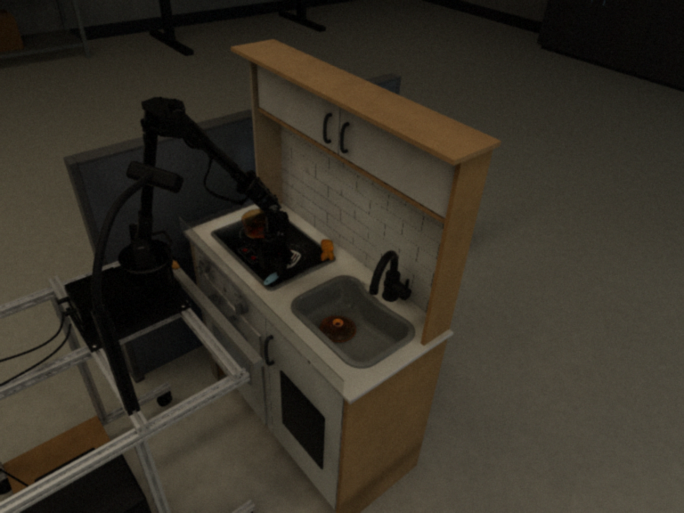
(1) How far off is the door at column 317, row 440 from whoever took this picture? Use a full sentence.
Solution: The door at column 317, row 440 has a depth from the camera of 114.1 cm.
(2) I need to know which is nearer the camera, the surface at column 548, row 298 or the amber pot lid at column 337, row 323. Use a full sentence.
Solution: Comparing the surface at column 548, row 298 and the amber pot lid at column 337, row 323, the smaller distance from the camera belongs to the amber pot lid at column 337, row 323.
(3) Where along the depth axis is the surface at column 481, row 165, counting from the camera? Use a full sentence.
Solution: The scene depth at the surface at column 481, row 165 is 84.7 cm.
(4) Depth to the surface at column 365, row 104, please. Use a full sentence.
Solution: The surface at column 365, row 104 appears at a camera distance of 92.0 cm.
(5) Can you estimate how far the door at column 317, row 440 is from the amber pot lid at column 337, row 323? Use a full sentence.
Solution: The actual distance between the amber pot lid at column 337, row 323 and the door at column 317, row 440 is close to 25.6 cm.
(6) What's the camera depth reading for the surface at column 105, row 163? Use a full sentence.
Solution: Judging by eye, the surface at column 105, row 163 is 120.8 cm from the camera.
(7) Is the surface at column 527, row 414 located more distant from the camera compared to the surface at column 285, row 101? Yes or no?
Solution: Yes
